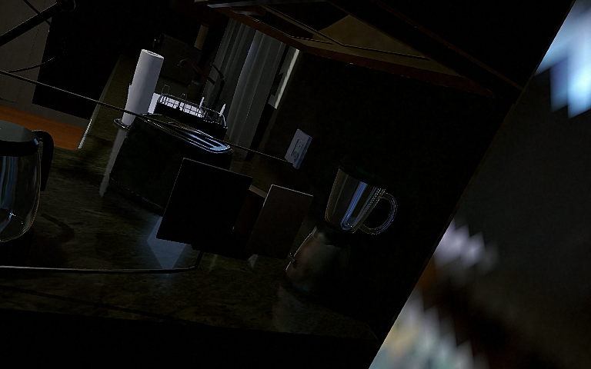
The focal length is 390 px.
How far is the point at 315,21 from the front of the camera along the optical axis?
1430 millimetres

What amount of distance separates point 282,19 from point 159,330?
3.752 feet

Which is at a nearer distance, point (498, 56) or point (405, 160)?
point (498, 56)

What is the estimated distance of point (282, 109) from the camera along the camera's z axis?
1.513 metres

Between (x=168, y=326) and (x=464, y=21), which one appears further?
(x=168, y=326)

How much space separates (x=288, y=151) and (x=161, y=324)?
802mm

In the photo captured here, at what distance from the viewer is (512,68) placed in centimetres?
61.6

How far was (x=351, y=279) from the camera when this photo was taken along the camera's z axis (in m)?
0.892

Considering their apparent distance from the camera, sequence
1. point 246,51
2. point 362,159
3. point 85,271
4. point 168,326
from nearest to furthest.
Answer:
point 85,271, point 168,326, point 362,159, point 246,51

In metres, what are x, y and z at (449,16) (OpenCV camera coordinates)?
(0.217, -0.236, 0.542)

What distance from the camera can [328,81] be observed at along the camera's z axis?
1237mm

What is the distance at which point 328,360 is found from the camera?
740mm

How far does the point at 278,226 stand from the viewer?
0.580m

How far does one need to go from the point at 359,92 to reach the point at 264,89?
2.212 feet

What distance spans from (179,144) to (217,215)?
0.371 metres

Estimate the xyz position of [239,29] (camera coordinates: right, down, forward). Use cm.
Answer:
(-32.2, -89.5, 222.6)

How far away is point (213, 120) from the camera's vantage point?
2.234m
